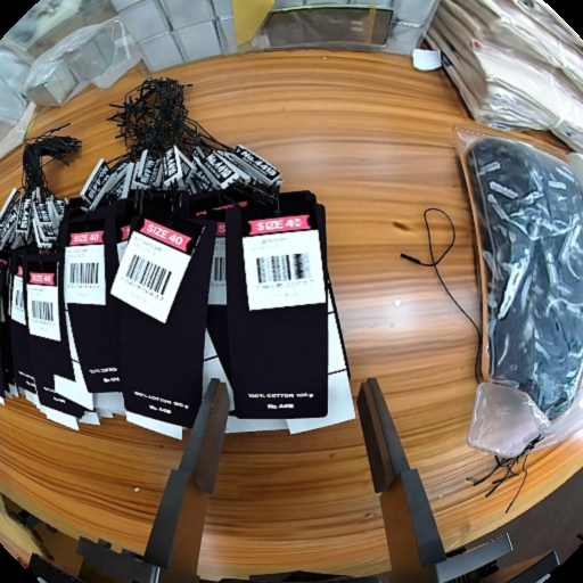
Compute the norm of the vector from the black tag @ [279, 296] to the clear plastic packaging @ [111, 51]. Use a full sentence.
The 3D distance between the black tag @ [279, 296] and the clear plastic packaging @ [111, 51] comes to 0.297 metres.
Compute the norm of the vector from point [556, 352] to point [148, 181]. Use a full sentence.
The 3D distance between point [556, 352] and point [148, 181] comes to 0.288 metres.
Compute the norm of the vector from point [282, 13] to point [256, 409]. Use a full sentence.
The 3D distance between point [282, 13] and point [256, 409] comes to 0.296 metres.
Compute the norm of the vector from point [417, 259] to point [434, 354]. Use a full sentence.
The 3D distance between point [417, 259] and point [434, 354] comes to 0.065 metres.
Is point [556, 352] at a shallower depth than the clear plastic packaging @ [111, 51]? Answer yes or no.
yes
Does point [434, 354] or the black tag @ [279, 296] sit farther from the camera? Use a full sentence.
Of point [434, 354] and the black tag @ [279, 296], the one farther from the camera is point [434, 354].
